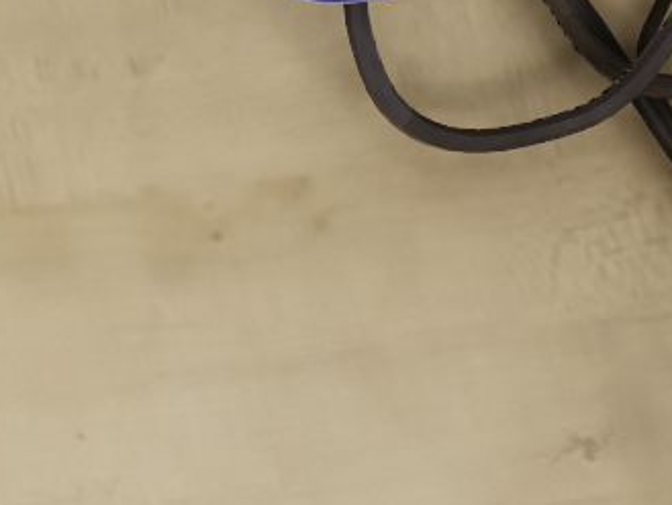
What distance is there between the point at (558, 454) and the point at (278, 215)? Give it in metres. A rough figure will do. 0.1
what depth is the point at (593, 195) at
Give it in metres. A rough figure will do. 2.1
is the point at (240, 379) closer than 5 m to the camera
(yes/no) yes
What depth does the camera see the point at (60, 3) at? Give it in metres. A rough figure will do. 2.0
Kindly provide the distance between the point at (60, 3) and the point at (240, 379). Give it in metres. A rough figure will do. 0.1
